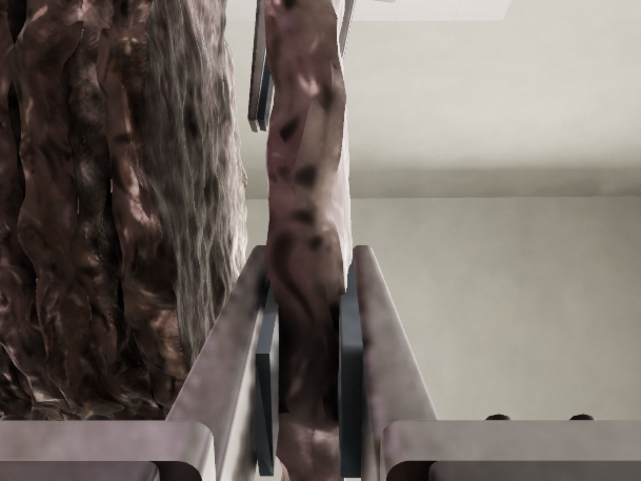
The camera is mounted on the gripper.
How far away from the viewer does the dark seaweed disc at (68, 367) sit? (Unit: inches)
Looks like 6.9 in.
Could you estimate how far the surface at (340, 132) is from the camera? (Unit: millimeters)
The camera is 115 mm from the surface at (340, 132).
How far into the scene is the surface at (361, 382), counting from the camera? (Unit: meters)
I'd estimate 0.095 m.
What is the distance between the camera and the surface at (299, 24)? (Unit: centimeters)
Approximately 11.6 cm.
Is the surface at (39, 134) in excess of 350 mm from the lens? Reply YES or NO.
NO
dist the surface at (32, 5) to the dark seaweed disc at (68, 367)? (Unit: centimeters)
Close to 9.2 cm.
